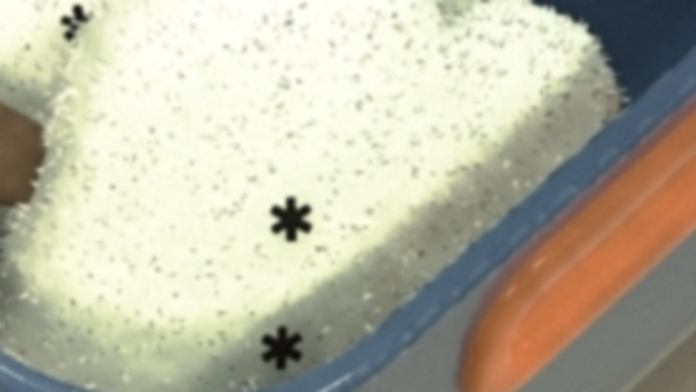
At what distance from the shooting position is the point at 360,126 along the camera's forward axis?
56.3cm

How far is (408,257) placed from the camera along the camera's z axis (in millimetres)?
567

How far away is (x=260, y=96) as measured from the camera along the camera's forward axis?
0.559 m

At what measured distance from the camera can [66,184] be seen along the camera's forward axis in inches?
22.14

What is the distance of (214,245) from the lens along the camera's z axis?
1.830 feet

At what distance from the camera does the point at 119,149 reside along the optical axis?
558 millimetres

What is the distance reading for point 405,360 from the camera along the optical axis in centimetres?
52.6
